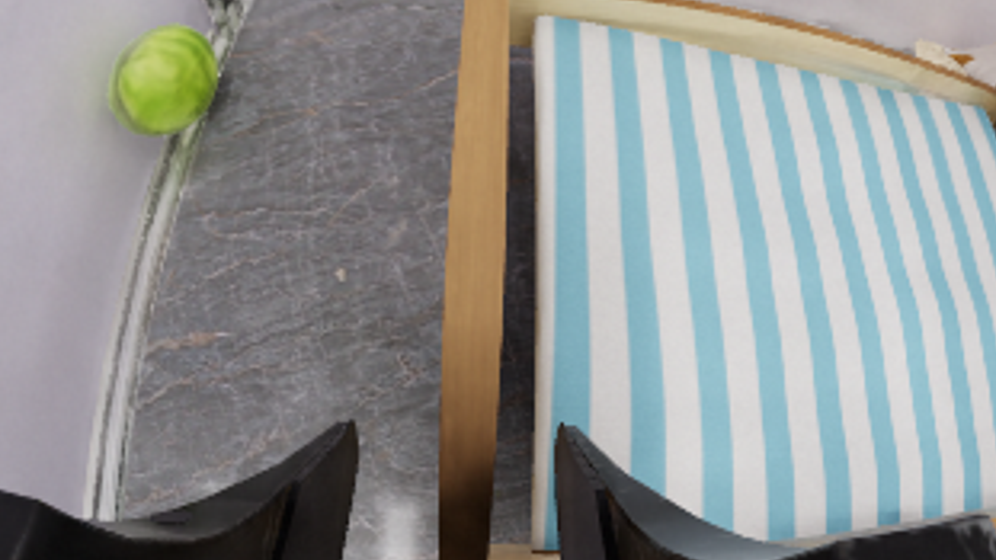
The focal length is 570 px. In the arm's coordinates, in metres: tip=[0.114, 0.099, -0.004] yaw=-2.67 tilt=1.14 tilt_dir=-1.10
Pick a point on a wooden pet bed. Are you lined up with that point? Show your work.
Wooden pet bed: pixel (734, 222)
Spot straight below the gripper: (456, 432)
Error right in the picture ≈ 0.159 m
Error up in the picture ≈ 0.138 m
Picture right, in the arm's axes = (cos(yaw), sin(yaw)) = (cos(-2.67), sin(-2.67)) = (-0.891, -0.454)
Picture up, in the arm's axes = (-sin(yaw), cos(yaw)) = (0.454, -0.891)
Move = error right × picture right + error up × picture up = 0.159 × (-0.891, -0.454) + 0.138 × (0.454, -0.891) = (-0.079, -0.195) m
Goal = tip + move = (0.114, 0.099) + (-0.079, -0.195) = (0.035, -0.096) m
Length of the move = √((-0.079)² + (-0.195)²) = 0.210 m
Lined up (within 0.02 m)? 0.210 ≥ 0.02, so no
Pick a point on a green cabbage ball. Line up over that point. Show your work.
Green cabbage ball: pixel (184, 62)
Spot straight below the gripper: (456, 432)
Error right in the picture ≈ -0.236 m
Error up in the picture ≈ 0.302 m
Picture right, in the arm's axes = (cos(yaw), sin(yaw)) = (cos(-2.67), sin(-2.67)) = (-0.891, -0.454)
Picture up, in the arm's axes = (-sin(yaw), cos(yaw)) = (0.454, -0.891)
Move = error right × picture right + error up × picture up = -0.236 × (-0.891, -0.454) + 0.302 × (0.454, -0.891) = (0.347, -0.162) m
Goal = tip + move = (0.114, 0.099) + (0.347, -0.162) = (0.461, -0.063) m
Length of the move = √(0.347² + (-0.162)²) = 0.383 m
Lined up before moving (within 0.02 m)? 0.383 ≥ 0.02, so no
